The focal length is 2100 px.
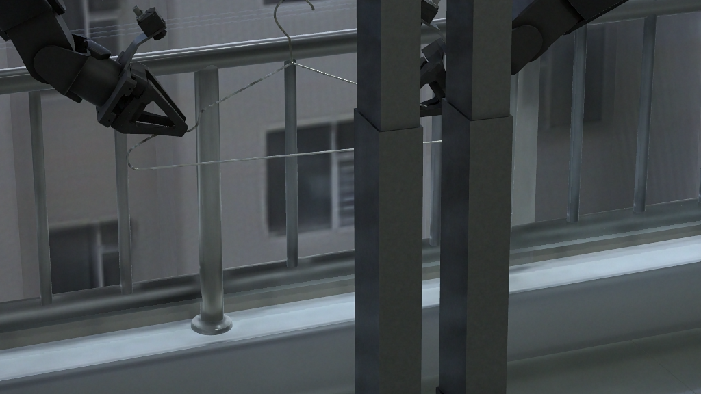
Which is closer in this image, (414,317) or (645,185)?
(414,317)

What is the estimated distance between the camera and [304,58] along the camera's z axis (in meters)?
3.352

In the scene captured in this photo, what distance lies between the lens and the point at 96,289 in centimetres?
336.9

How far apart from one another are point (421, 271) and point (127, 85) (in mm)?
490

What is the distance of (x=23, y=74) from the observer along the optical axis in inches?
125.25

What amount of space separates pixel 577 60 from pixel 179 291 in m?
0.773

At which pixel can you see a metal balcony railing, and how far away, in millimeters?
(89, 305), 3371 millimeters

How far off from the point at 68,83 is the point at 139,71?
93 mm

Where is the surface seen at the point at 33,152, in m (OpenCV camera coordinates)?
(-0.489, -0.068, 3.241)

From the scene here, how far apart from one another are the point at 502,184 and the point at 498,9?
18.0 centimetres

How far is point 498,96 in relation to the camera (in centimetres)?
204.8

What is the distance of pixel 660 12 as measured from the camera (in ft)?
11.678

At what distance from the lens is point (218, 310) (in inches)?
135.70

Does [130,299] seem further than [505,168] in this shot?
Yes

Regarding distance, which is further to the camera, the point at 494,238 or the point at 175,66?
the point at 175,66

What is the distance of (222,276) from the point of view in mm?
3431

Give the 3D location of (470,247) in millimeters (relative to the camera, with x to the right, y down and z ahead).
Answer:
(120, 50, 2095)

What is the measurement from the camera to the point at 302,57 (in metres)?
3.345
